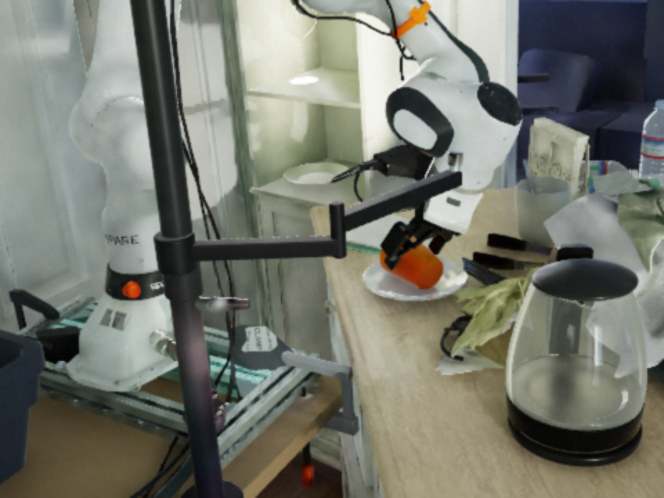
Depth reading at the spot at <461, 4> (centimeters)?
As far as I can tell, the spot at <461, 4> is 191 cm from the camera.
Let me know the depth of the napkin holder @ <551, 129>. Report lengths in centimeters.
The z-distance from the camera to the napkin holder @ <551, 129> is 161 cm.
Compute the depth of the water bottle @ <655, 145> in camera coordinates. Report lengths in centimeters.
The distance between the lens and the water bottle @ <655, 145> is 160 cm.
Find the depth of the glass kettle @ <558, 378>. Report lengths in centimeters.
The camera sees the glass kettle @ <558, 378> at a depth of 91 cm.
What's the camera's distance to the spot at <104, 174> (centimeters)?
Seen from the camera, the spot at <104, 174> lies at a depth of 195 cm.
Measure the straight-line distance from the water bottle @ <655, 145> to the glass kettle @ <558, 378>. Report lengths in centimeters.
The direct distance between the water bottle @ <655, 145> and the glass kettle @ <558, 378> works out to 84 cm.
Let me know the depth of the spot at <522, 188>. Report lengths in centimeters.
In camera coordinates, the spot at <522, 188> has a depth of 151 cm.
